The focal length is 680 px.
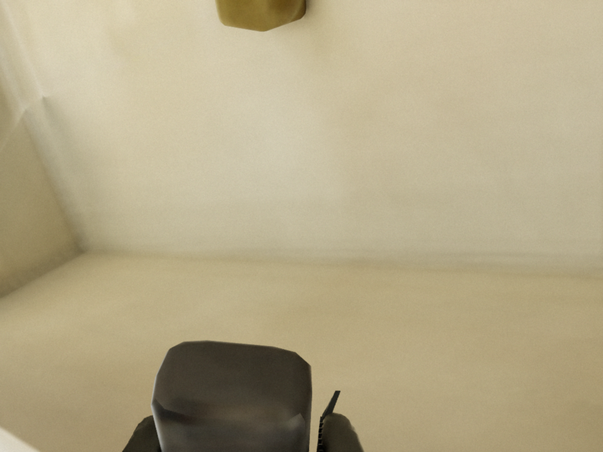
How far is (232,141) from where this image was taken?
17.97 inches

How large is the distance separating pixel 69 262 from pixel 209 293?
0.917 feet

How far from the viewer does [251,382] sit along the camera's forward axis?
82mm

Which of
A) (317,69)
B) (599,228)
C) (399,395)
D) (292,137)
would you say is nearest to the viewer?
(399,395)

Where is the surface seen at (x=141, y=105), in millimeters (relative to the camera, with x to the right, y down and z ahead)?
(-122, -91, 518)

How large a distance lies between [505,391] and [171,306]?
0.259m

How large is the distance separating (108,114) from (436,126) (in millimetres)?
319

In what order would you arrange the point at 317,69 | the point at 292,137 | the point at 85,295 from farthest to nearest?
1. the point at 85,295
2. the point at 292,137
3. the point at 317,69

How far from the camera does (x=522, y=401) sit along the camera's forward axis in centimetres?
23.8

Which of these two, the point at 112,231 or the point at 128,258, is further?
the point at 112,231

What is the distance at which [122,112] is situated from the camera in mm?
541

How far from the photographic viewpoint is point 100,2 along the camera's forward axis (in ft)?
1.638

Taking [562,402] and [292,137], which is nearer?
[562,402]

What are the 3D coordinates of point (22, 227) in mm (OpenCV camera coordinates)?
(-268, 1, 655)

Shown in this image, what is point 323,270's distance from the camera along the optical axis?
0.416 metres

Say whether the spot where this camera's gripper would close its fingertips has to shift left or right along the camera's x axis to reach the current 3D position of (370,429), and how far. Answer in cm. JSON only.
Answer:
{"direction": "right", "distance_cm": 3.3}

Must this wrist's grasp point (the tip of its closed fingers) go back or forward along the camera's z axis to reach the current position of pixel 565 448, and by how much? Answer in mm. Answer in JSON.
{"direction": "forward", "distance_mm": 105}

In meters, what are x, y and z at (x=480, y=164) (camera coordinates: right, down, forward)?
(0.086, -0.030, 0.328)

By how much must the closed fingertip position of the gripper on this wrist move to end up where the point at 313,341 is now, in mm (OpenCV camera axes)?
(14, 25, 232)

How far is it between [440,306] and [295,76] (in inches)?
6.22

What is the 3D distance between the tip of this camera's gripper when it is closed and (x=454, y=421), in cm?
15.2

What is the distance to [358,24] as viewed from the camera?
344 mm

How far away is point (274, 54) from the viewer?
1.298 ft

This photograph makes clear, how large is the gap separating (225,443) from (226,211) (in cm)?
41.7

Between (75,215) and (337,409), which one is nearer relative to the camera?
(337,409)

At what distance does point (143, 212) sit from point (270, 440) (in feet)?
1.712

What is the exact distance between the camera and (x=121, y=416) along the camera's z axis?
318 mm
